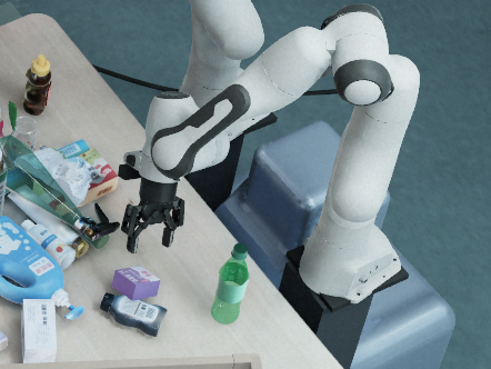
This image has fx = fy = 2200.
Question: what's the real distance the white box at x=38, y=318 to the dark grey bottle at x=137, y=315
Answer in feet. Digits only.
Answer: 0.7

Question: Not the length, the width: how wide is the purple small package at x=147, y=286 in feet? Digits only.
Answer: 0.3

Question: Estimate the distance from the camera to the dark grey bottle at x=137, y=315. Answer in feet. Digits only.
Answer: 14.6

